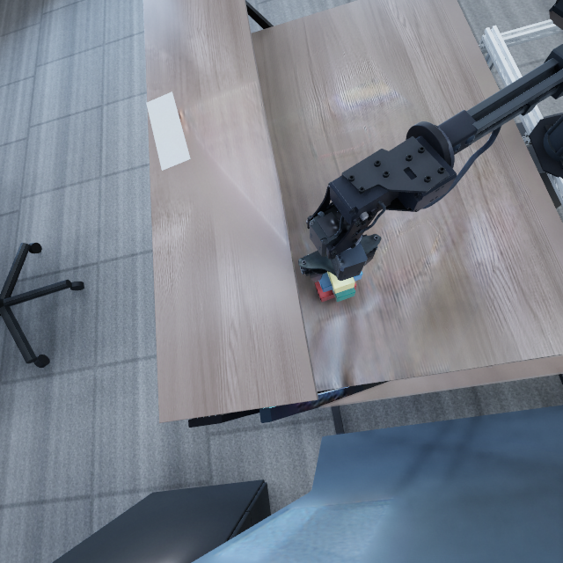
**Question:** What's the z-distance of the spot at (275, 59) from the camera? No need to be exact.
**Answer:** 0.7 metres

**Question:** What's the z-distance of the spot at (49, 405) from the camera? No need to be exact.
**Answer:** 1.3 metres

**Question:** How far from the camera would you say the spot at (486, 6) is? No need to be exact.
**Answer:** 1.5 metres

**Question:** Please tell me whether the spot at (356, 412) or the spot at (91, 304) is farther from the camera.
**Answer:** the spot at (91, 304)

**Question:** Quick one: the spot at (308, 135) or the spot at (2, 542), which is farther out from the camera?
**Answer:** the spot at (2, 542)

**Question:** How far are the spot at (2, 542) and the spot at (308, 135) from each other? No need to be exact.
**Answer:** 1.9 metres

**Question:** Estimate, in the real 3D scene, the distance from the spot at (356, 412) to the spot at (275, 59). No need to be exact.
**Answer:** 1.1 metres

